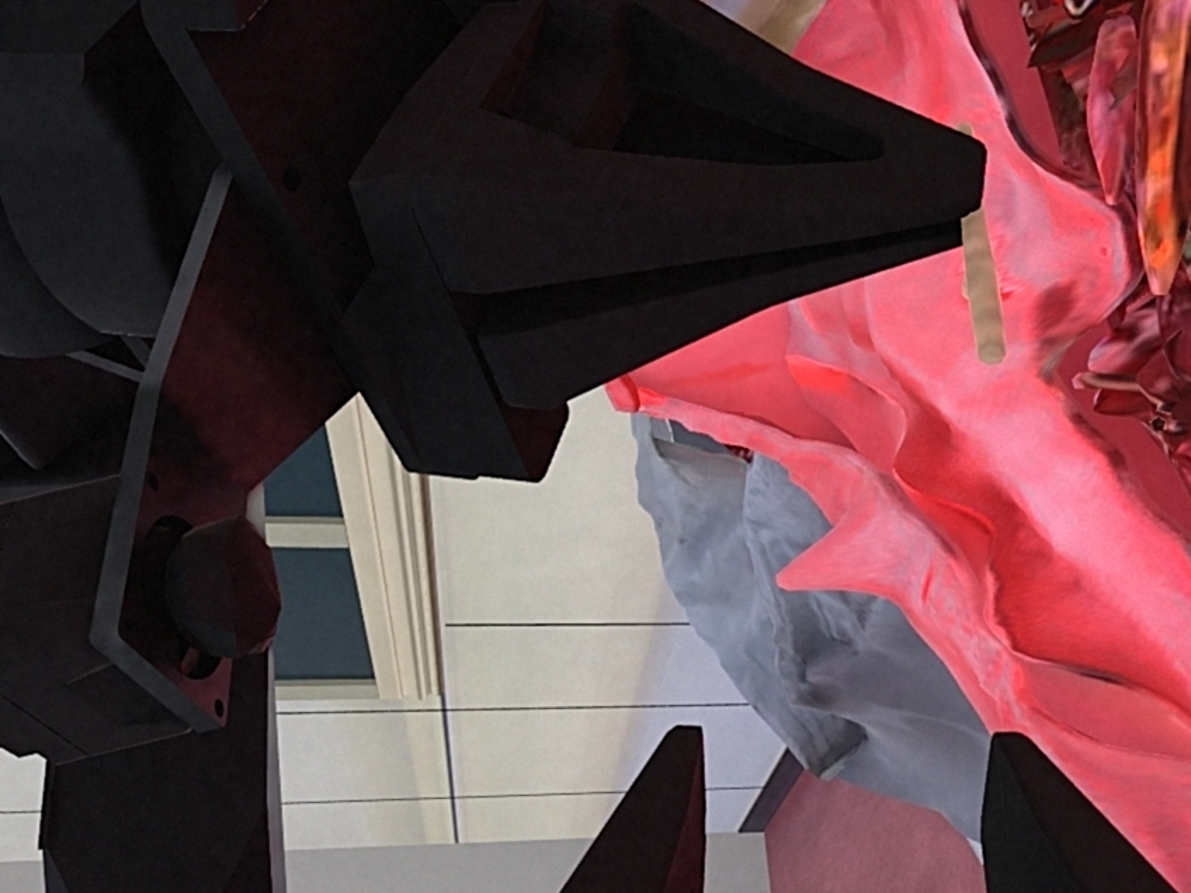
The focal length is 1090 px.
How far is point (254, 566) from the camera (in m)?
0.134
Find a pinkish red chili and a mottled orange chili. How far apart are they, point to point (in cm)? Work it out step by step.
Pinkish red chili: pixel (1114, 152), depth ~ 31.1 cm
Mottled orange chili: pixel (1186, 28), depth ~ 27.8 cm
Offset across the image ~ 2.4 cm
Depth offset = 31.1 - 27.8 = 3.3 cm
Total distance = sqrt(offset across the image**2 + depth offset**2) = sqrt(2.4**2 + 3.3**2) = 4.1 cm
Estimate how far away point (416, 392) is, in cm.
18.5
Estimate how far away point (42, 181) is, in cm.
16.7
